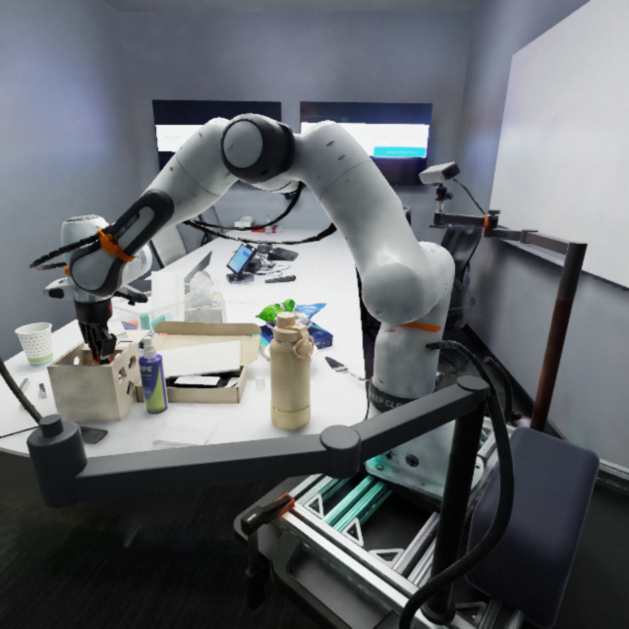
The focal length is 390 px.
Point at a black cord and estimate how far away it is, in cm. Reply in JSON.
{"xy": [506, 501], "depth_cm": 34.6}
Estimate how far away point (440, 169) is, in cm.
89.5
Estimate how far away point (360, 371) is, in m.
1.173
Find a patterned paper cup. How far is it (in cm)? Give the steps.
Pixel: (34, 346)
Edges: (32, 323), (37, 368)
Size in pixels = sqrt((37 - 32)^2 + (368 - 323)^2) = 45 px
True size: about 13.8 cm
Depth = focal length * true size / size in pixels = 390 * 13.8 / 45 = 119.6 cm
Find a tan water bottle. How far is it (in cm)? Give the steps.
Pixel: (297, 415)
Edges: (270, 384), (310, 384)
Size in pixels = 310 - 270 = 40 px
True size: about 8.8 cm
Depth = focal length * true size / size in pixels = 390 * 8.8 / 40 = 85.8 cm
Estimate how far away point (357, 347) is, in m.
1.334
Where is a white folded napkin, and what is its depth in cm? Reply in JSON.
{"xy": [177, 427], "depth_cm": 89.0}
